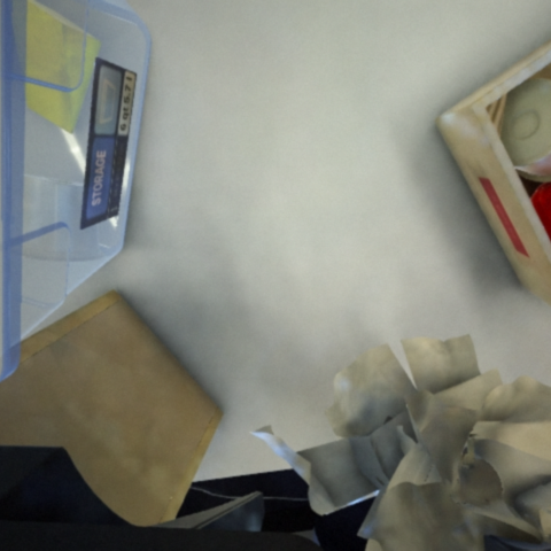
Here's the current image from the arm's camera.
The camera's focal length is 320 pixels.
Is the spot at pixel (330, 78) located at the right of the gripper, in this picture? No
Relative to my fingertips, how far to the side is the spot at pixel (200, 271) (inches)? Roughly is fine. 4 in left
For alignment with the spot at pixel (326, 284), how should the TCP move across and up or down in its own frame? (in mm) 16 mm left; 57 mm up
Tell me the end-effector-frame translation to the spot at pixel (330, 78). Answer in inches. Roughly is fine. 1 in left; 7 in up; 5 in forward
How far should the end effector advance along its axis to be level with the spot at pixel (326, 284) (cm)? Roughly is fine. 12 cm
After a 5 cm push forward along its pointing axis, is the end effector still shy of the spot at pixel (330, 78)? Yes
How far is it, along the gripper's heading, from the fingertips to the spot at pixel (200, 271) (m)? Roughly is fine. 0.12 m
